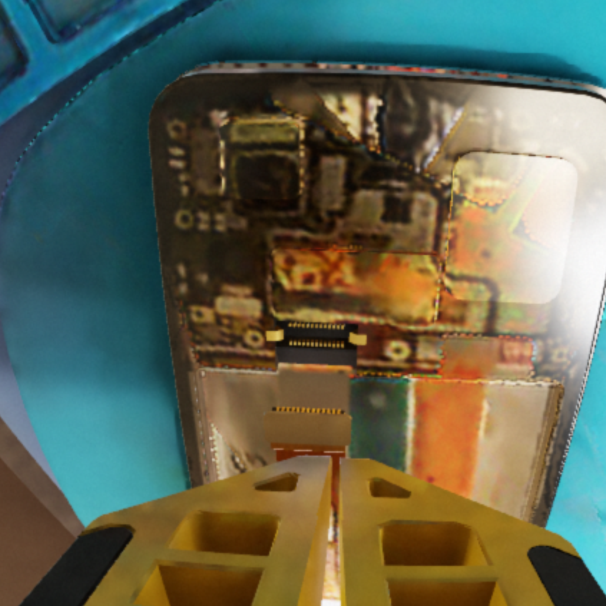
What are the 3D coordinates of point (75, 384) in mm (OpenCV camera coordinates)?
(-46, 16, 127)

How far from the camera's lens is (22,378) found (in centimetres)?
12.8

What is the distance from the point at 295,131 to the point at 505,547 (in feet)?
0.195

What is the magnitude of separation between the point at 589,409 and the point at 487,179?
0.054m

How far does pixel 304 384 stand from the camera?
114mm

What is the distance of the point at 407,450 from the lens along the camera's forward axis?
11.9 cm

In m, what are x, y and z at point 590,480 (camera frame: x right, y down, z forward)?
(0.059, 0.036, 0.124)

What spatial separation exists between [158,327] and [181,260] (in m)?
0.021

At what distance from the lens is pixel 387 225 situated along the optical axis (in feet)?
0.315

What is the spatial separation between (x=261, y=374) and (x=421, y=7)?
0.065 meters

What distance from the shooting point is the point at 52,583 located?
57mm

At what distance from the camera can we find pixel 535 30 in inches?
3.49

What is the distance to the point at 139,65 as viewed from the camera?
0.320ft

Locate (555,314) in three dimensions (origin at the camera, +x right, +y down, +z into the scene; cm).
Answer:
(3.9, 0.2, 9.9)

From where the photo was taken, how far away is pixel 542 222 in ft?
0.301

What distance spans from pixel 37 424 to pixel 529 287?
0.335 feet

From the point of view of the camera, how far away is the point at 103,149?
105 millimetres
